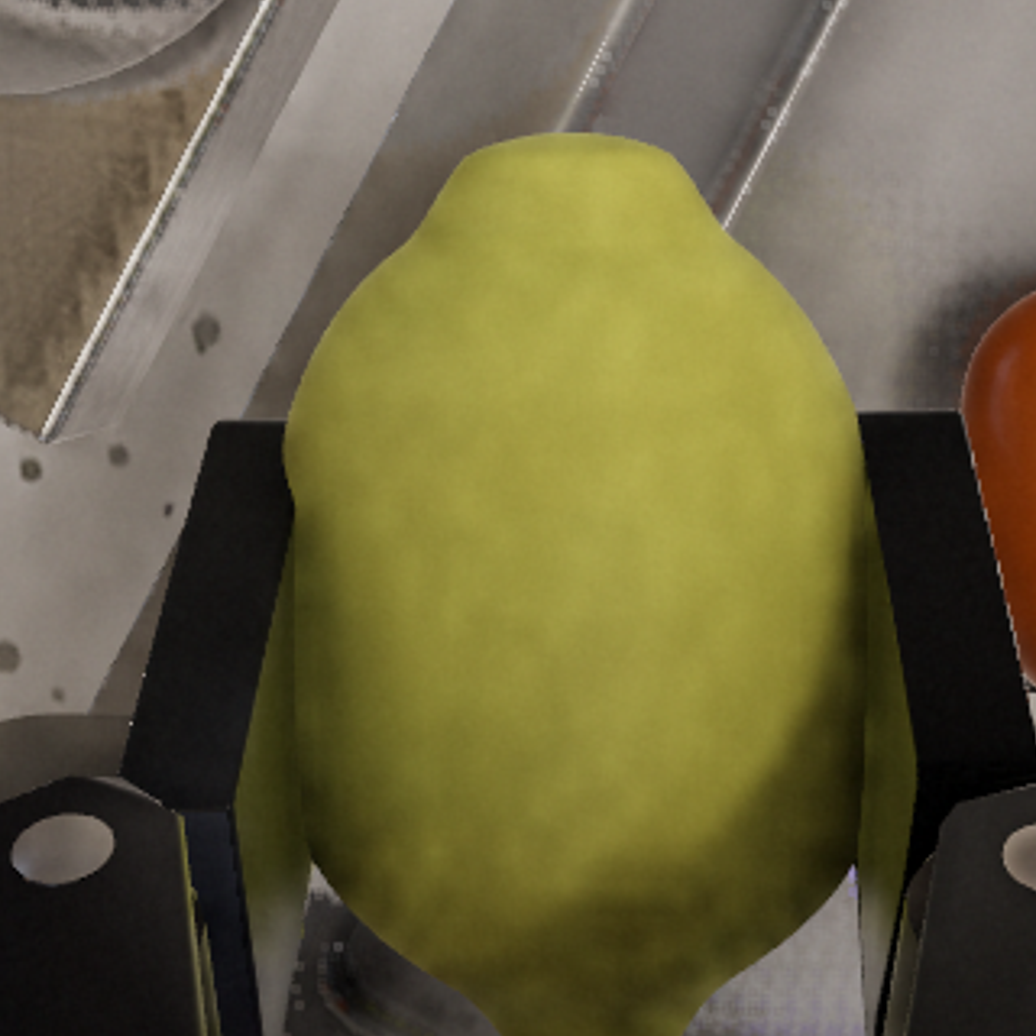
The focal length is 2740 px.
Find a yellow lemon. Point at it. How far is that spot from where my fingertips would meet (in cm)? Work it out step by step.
Where the fingertips would meet: at (588, 545), depth ≈ 17.7 cm
Yellow lemon: at (626, 454), depth ≈ 15.1 cm
Ahead = object depth - fingertip depth = 15.1 - 17.7 = -2.6 cm
Right of the fingertips ≈ 0.3 cm
Down from the fingertips ≈ -0.8 cm
Straight-line distance = √(ahead² + right² + down²) = √((-2.6)² + 0.3² + (-0.8)²) = 2.7 cm
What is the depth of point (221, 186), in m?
0.230
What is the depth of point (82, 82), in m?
0.212
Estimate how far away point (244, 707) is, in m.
0.144
